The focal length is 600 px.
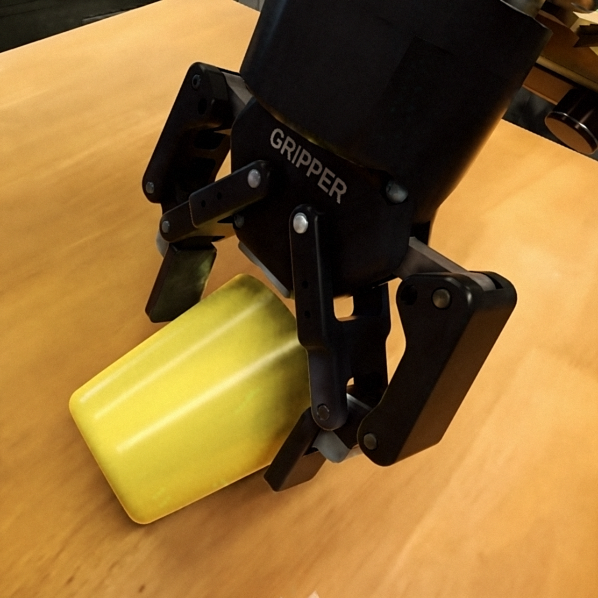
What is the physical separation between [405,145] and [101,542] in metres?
0.187

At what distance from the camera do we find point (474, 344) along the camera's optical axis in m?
0.159

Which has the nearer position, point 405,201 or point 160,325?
point 405,201

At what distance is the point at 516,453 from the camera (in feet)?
0.921

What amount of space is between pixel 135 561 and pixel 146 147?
278 mm

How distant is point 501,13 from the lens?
13.6cm

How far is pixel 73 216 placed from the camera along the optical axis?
1.175 ft

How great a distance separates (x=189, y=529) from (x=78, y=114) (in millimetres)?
317

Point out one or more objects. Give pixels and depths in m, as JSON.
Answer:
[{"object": "yellow cup", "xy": [224, 378], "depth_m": 0.212}]

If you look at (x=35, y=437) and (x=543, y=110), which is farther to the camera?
(x=543, y=110)

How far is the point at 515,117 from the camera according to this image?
5.687ft

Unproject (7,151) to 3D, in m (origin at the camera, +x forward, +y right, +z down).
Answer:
(0.393, -0.191, -0.096)

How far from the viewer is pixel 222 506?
0.815 feet

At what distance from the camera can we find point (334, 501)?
0.255 meters

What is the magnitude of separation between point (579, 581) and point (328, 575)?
10.2cm

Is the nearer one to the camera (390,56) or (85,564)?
(390,56)

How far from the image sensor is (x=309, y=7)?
14.4 centimetres

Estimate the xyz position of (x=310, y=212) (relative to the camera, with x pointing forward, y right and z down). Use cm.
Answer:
(17.6, 0.3, -2.5)
